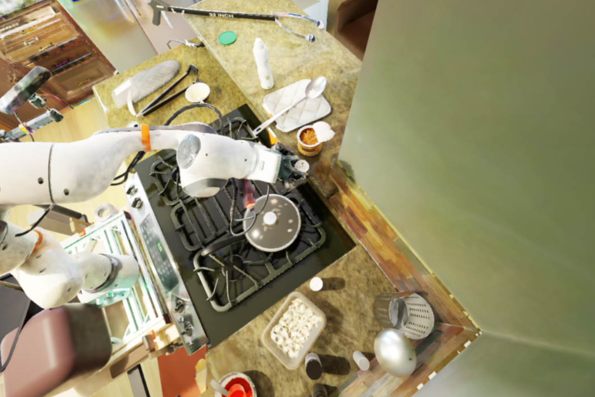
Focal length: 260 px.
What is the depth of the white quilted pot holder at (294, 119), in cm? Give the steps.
Physical size ≈ 21.0 cm
Edges: (277, 123), (327, 102)
Size in pixels = √((327 − 277)² + (123 − 102)²) = 54 px
Distance = focal length × physical size ÷ size in pixels = 260 × 21.0 ÷ 54 = 101.1 cm
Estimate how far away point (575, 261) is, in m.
0.29
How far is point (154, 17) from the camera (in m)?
1.33
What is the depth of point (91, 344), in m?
0.82
